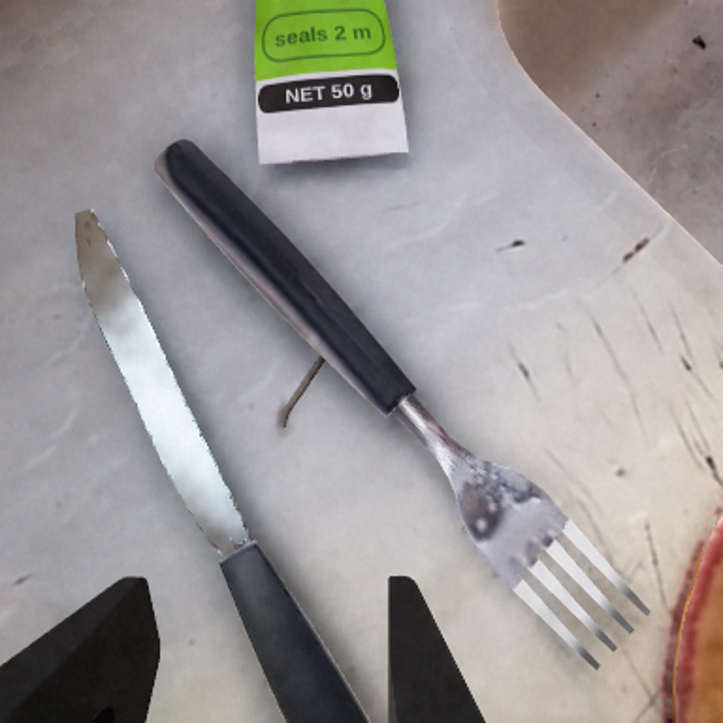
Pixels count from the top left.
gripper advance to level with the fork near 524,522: 6 cm.
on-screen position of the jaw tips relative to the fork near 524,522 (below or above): Below.
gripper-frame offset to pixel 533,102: Right 5 cm, up 5 cm and forward 13 cm.
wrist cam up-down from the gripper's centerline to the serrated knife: Down 6 cm.
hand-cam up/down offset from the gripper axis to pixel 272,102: Up 5 cm.
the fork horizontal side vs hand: Right.
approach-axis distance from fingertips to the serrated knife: 3 cm.
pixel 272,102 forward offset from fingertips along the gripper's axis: 11 cm.
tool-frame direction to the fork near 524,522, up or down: Down.
